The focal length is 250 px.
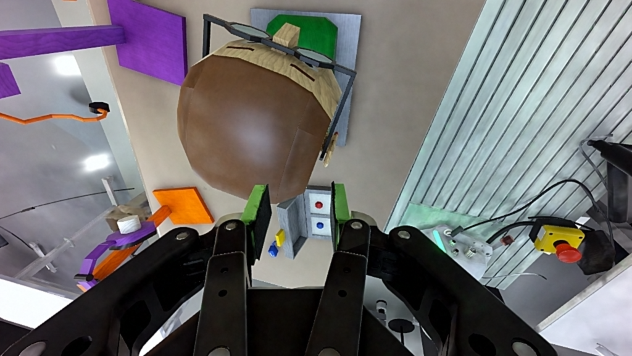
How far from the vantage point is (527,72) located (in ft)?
1.55

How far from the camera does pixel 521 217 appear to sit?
0.64 metres

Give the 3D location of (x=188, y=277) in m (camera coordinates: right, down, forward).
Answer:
(-0.053, 0.042, 0.104)

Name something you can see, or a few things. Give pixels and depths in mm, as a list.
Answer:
- purple stand [161,50]: 420 mm
- orange stand [180,212]: 643 mm
- neckband [105,107]: 356 mm
- headset [118,239]: 454 mm
- spectacles [324,63]: 207 mm

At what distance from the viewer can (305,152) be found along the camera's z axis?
0.21 meters

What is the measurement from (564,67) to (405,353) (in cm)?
63.8

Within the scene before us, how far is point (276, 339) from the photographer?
65mm

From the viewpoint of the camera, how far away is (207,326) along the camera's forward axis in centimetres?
6.3

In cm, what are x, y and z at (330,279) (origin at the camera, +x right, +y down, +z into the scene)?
(0.4, 3.1, 7.6)

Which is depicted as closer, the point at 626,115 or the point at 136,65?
the point at 136,65

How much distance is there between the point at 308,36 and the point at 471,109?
1.283 feet

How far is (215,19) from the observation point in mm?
213

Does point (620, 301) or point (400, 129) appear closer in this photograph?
point (400, 129)

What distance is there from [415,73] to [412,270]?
0.35m

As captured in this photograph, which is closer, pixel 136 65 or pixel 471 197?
pixel 136 65

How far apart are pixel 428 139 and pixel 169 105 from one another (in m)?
0.56

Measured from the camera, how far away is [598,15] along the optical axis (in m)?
0.41

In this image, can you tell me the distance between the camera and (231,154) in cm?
19.8
